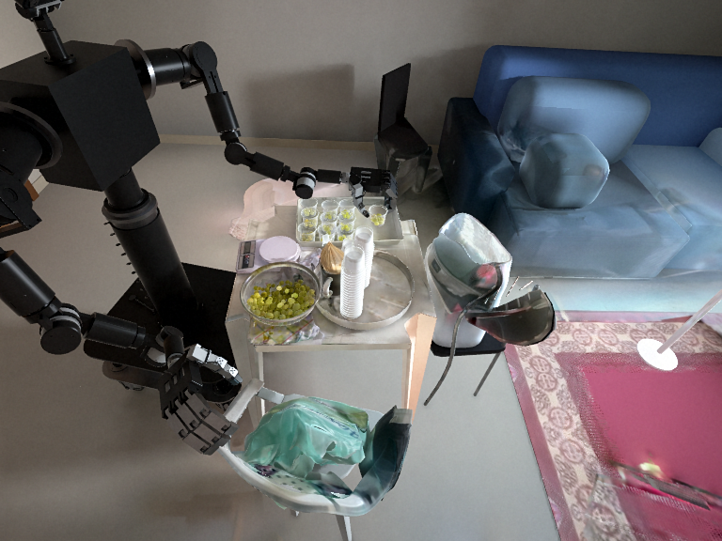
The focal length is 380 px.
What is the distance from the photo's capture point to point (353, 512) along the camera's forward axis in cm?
92.6

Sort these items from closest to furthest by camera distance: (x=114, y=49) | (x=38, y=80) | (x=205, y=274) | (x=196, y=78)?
(x=38, y=80) → (x=114, y=49) → (x=196, y=78) → (x=205, y=274)

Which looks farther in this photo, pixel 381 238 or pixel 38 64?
pixel 381 238

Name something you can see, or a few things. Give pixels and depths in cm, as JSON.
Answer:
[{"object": "white plastic chair", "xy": [310, 490], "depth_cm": 96.9}, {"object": "dark curved shell", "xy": [530, 311], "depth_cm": 122.5}, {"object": "green plastic bag", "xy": [274, 437], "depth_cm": 109.8}]

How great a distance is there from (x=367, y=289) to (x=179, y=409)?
71.6cm

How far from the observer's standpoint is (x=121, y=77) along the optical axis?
104.1 cm

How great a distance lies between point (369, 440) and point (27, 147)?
46.01 inches

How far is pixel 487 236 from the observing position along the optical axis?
4.856 feet

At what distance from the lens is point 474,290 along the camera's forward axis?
132.0 cm

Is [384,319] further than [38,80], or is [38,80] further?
[384,319]

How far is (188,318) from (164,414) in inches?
31.64

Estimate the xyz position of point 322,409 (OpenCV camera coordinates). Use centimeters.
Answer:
(-11.8, 43.1, 119.4)

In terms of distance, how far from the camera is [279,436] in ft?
3.579

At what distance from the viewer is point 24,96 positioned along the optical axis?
34.51 inches

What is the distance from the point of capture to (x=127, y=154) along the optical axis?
1.110 metres

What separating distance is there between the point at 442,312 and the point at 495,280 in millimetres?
246

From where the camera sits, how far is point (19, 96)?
88.0 cm

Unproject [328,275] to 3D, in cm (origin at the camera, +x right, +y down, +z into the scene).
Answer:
(-10.9, 1.7, 128.6)
